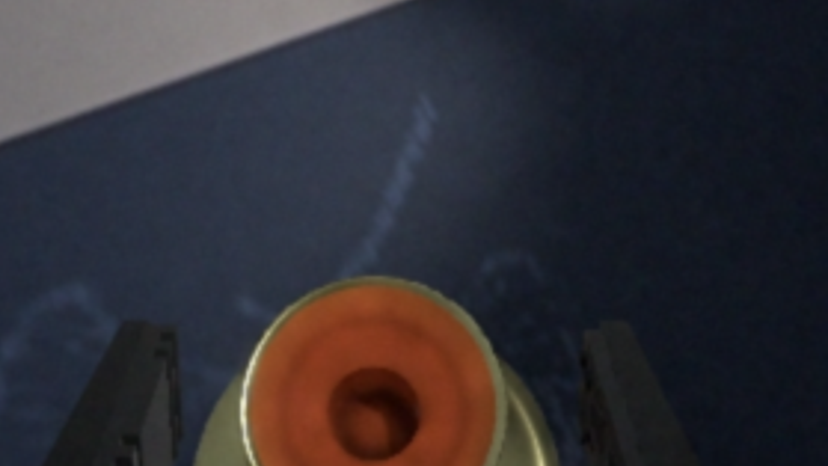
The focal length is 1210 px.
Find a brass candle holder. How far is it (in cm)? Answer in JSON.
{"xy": [384, 440], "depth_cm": 16.8}
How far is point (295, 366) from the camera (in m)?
0.16
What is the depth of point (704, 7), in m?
0.27
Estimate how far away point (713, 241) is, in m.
0.24
